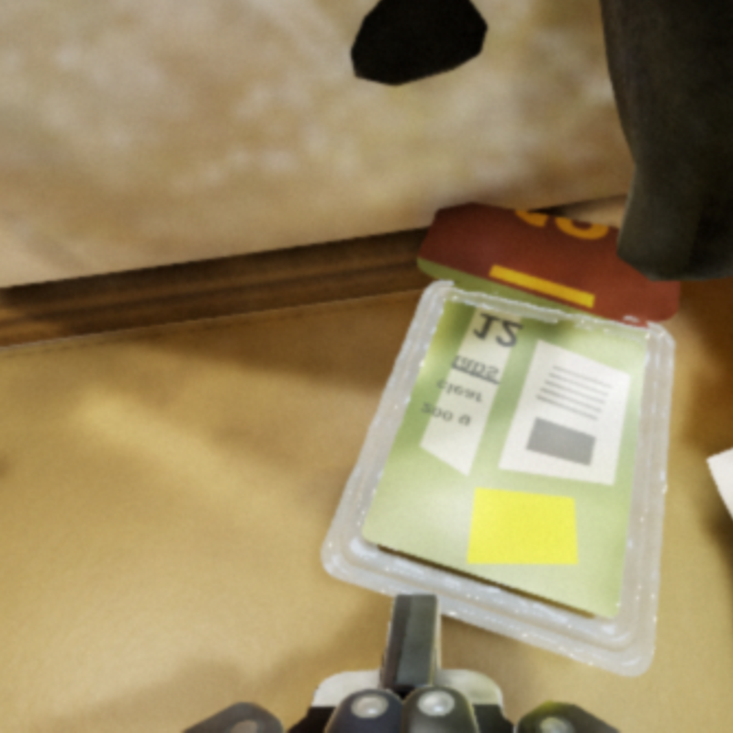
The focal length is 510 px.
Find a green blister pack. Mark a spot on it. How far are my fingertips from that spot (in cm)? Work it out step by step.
Where the fingertips would meet: at (416, 635), depth ~ 12.8 cm
Green blister pack: at (554, 499), depth ~ 14.3 cm
Forward = object depth - fingertip depth = 14.3 - 12.8 = 1.5 cm
Right of the fingertips ~ 3.8 cm
Down from the fingertips ~ -2.9 cm
Distance = sqrt(forward**2 + right**2 + down**2) = sqrt(1.5**2 + 3.8**2 + (-2.9)**2) = 5.0 cm
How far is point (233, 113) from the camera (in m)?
0.132
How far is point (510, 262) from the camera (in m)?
0.191
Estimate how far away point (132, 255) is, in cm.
19.0
